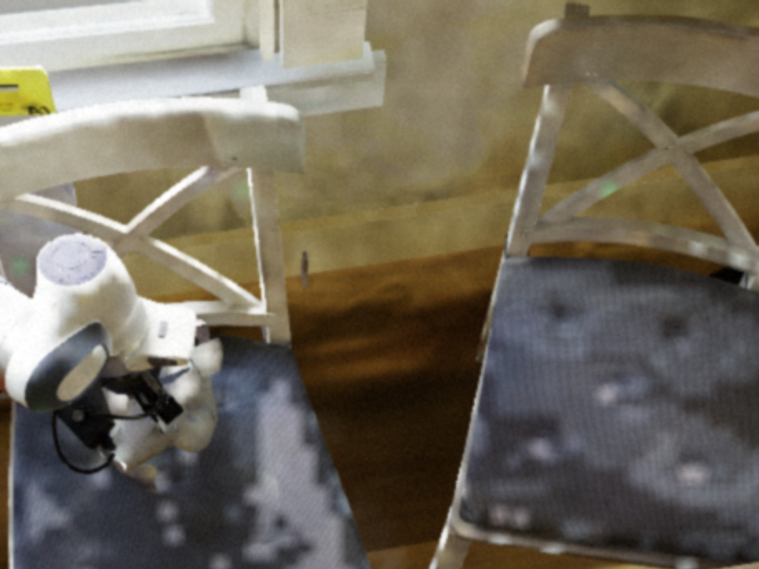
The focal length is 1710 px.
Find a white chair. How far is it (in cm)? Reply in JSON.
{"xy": [658, 453], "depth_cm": 222.5}
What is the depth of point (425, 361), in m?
2.745
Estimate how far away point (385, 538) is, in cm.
263.6
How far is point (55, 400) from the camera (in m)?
1.740
